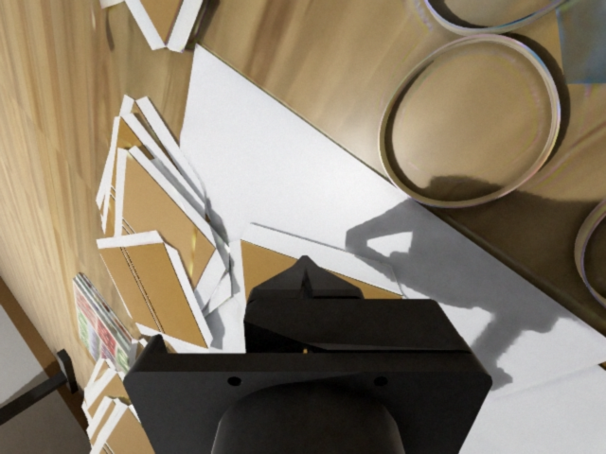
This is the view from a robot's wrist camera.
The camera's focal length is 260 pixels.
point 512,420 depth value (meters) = 0.173
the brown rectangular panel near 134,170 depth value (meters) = 0.298
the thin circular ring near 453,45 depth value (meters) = 0.121
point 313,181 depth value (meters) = 0.192
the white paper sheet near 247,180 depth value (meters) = 0.229
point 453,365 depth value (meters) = 0.071
